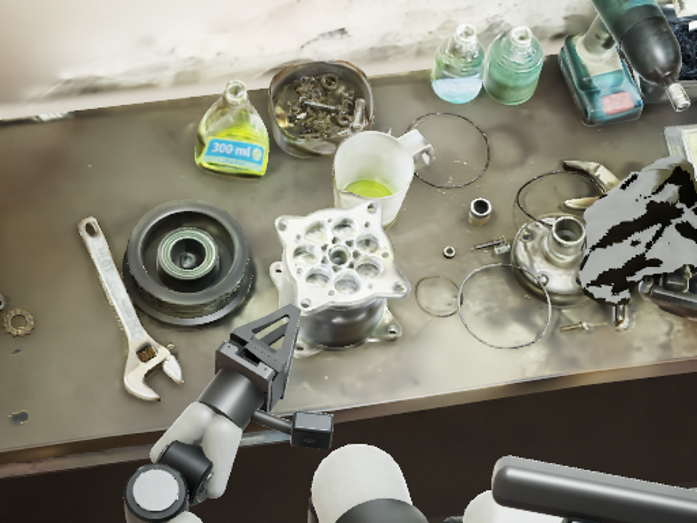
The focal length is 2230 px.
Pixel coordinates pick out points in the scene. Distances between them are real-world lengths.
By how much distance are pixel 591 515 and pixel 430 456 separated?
136.7 cm

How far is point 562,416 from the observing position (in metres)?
3.117

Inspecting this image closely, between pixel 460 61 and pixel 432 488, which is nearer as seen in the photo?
pixel 460 61

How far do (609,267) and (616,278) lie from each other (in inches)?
0.56

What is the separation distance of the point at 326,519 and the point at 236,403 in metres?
0.360

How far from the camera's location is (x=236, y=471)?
3037mm

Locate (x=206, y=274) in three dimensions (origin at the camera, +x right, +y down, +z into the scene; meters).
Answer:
(-0.155, 0.014, 2.428)

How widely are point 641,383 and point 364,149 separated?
812mm

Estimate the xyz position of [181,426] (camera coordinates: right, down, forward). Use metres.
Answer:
(-0.169, 0.168, 2.267)

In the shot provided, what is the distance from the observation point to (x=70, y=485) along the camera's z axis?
3.009 m

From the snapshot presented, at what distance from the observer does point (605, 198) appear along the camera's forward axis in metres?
2.511

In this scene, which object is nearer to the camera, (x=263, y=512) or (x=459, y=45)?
(x=459, y=45)

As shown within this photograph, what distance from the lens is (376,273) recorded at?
2.394 m

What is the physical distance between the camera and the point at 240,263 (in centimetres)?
243.2

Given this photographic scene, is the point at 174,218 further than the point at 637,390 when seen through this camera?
No

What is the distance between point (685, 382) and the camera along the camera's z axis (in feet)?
10.362

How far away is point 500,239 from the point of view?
2.525 metres
